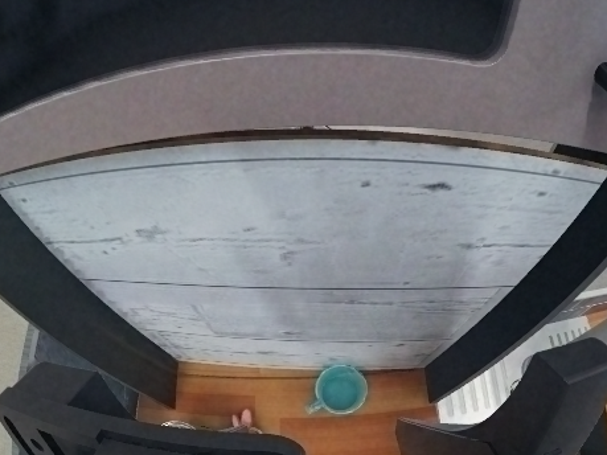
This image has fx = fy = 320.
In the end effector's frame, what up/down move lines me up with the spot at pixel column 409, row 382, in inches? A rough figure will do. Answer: down 6 inches
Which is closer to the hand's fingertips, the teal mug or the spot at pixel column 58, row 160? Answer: the spot at pixel column 58, row 160
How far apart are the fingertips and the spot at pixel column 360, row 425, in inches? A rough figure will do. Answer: 10 inches
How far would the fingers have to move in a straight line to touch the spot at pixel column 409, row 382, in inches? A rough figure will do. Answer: 11 inches
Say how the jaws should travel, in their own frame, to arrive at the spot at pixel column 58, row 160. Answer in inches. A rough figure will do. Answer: left 5 inches / up 5 inches / forward 1 inch
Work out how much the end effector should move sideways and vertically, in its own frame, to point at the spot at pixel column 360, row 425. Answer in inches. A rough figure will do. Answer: right 2 inches / down 7 inches
